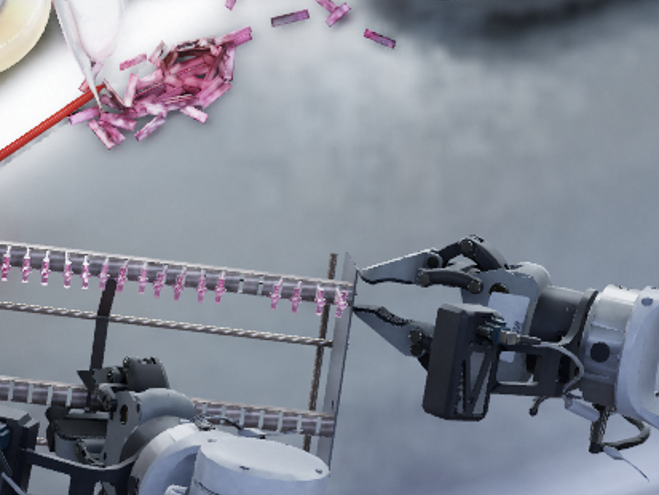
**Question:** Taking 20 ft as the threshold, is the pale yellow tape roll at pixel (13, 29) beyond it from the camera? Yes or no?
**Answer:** No.

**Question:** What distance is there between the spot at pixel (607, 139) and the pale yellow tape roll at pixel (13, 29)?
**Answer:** About 1.4 ft.

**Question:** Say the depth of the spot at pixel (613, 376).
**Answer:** About 6.9 ft.

